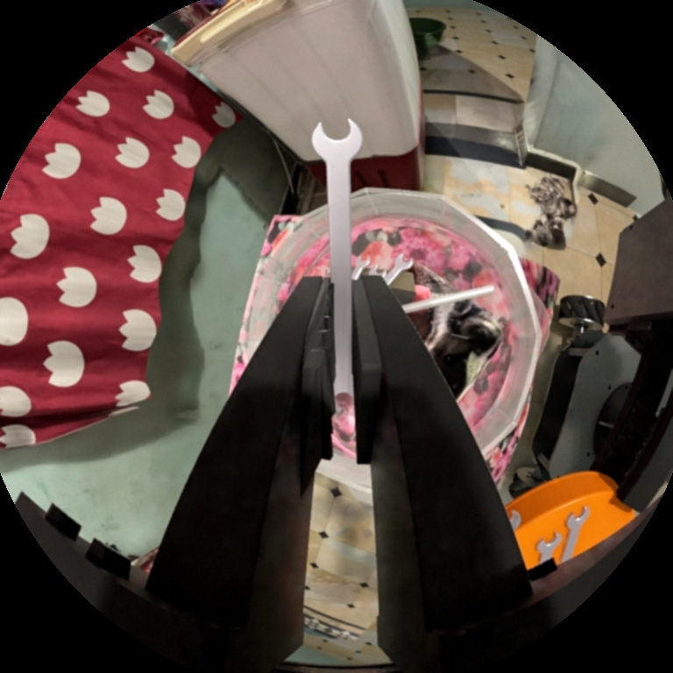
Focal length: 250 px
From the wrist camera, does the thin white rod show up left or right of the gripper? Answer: right
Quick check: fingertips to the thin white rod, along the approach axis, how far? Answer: 0.049m.
